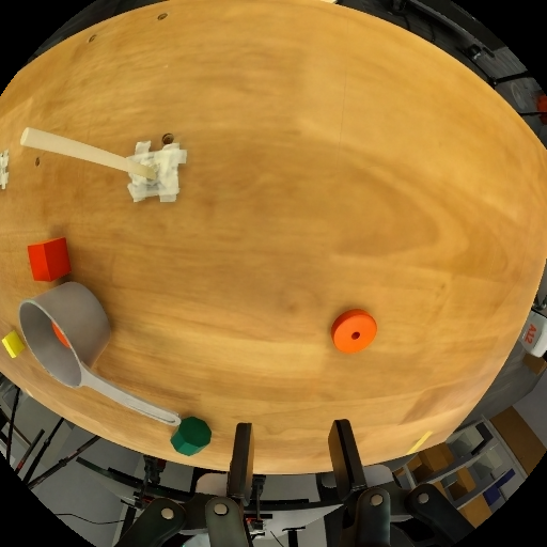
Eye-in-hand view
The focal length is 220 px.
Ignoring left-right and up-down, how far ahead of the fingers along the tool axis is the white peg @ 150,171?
roughly 7.1 cm
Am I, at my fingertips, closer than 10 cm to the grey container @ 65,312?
no
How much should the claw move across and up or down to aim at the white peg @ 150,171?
8.7 cm to the left / 12.5 cm up
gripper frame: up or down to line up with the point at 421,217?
up
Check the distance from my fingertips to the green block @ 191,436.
roughly 16.4 cm
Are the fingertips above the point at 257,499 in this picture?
yes
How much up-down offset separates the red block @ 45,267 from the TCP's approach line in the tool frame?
6.9 cm up
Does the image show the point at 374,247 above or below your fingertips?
above
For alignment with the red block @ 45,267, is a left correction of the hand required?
yes
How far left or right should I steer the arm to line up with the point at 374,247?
6.4 cm to the right
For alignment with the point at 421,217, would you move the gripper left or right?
right
